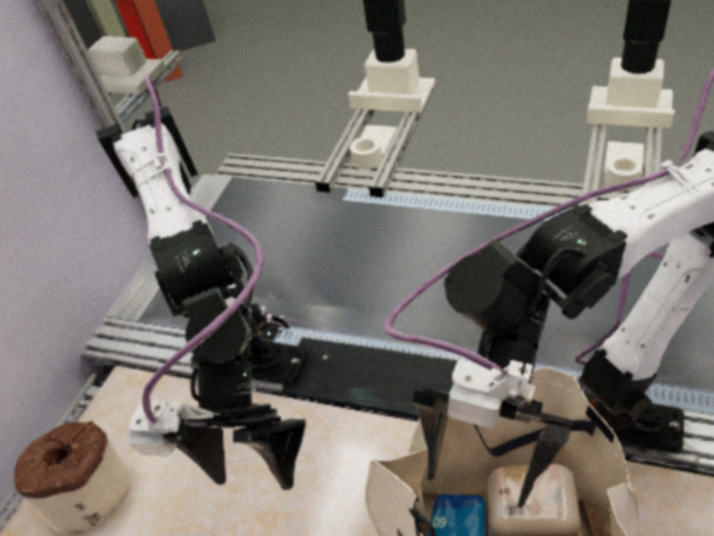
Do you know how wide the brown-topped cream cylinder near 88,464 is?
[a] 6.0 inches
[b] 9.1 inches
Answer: [a] 6.0 inches
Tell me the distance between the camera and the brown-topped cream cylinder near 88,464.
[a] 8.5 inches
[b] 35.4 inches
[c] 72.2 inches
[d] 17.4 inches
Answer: [b] 35.4 inches
